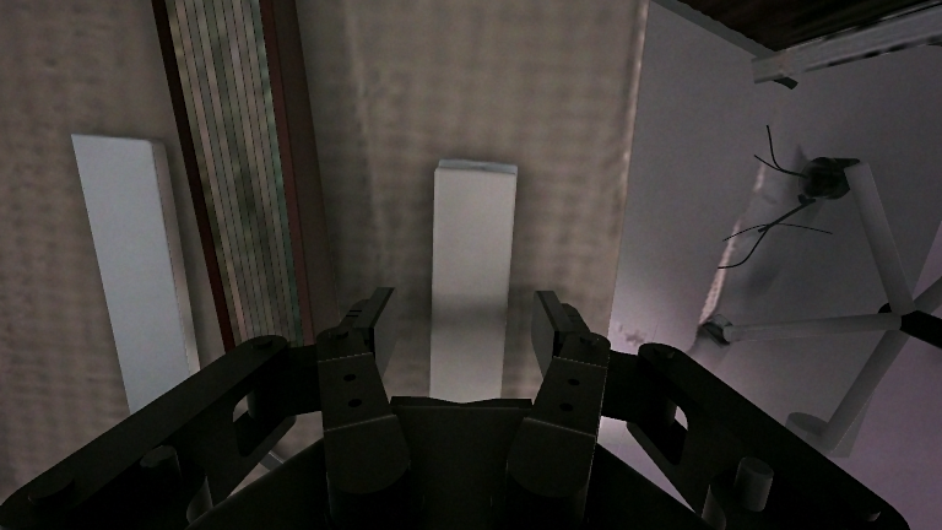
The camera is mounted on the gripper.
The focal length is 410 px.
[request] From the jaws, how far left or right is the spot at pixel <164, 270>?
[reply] Just about 12cm to the left.
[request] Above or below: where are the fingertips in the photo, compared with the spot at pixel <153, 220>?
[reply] The fingertips appear below the spot at pixel <153, 220> in the photo.
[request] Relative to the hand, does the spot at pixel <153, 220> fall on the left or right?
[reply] Easy: left.
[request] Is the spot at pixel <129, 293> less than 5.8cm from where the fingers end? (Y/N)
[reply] N
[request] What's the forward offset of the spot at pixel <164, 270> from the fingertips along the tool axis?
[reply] Something like 1cm.
